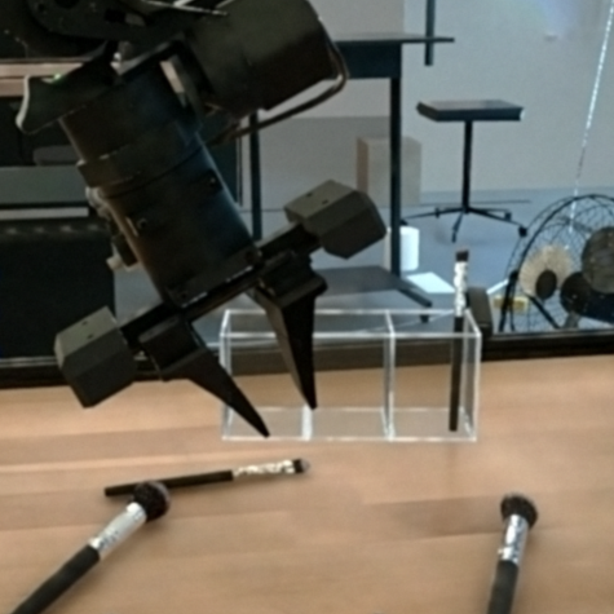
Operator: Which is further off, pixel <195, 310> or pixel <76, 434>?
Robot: Pixel <76, 434>
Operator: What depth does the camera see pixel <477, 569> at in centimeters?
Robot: 62.4 centimetres
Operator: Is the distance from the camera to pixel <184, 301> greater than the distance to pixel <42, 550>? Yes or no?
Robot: No
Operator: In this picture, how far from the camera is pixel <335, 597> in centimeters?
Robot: 59.4 centimetres
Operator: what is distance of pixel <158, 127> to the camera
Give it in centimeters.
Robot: 53.0 centimetres
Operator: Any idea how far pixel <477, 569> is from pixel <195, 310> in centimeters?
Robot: 21.4 centimetres
